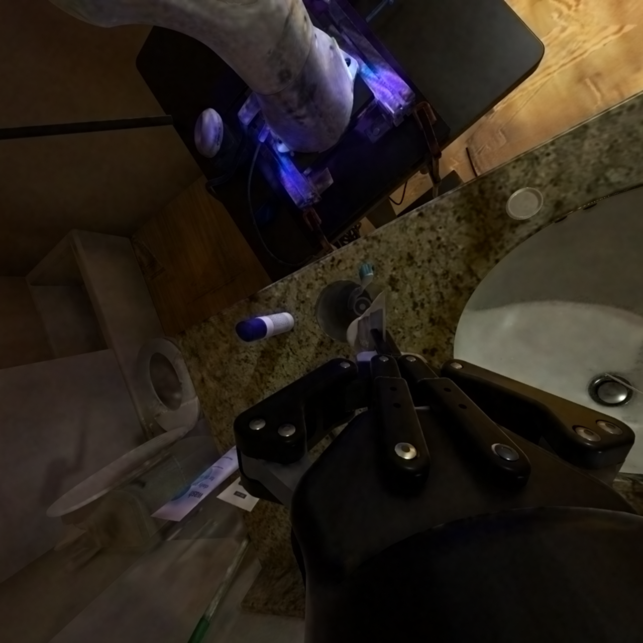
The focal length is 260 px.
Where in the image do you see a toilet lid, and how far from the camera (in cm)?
(151, 452), 111.3 cm

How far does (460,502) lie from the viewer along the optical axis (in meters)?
0.06

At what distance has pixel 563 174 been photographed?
0.32m

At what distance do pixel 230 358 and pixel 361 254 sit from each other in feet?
1.11

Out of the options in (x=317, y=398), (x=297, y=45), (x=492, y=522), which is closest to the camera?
(x=492, y=522)

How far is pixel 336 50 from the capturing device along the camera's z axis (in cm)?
38.6

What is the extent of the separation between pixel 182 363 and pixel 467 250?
134.0cm

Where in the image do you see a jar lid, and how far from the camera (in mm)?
(522, 201), 337 mm

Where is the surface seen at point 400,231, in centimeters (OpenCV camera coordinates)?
(11.9, -13.6, 39.8)

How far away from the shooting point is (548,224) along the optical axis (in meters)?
0.33

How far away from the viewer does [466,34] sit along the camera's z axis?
432mm

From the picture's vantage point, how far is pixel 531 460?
7.3 centimetres

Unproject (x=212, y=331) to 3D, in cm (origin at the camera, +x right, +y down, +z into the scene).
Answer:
(-23.1, 2.1, 56.1)

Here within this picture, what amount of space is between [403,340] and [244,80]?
42.1 centimetres

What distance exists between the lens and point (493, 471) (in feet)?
0.21

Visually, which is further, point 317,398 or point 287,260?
point 287,260

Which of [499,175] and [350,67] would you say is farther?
[350,67]

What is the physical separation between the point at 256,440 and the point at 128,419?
1.85 metres

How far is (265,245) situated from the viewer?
0.59m
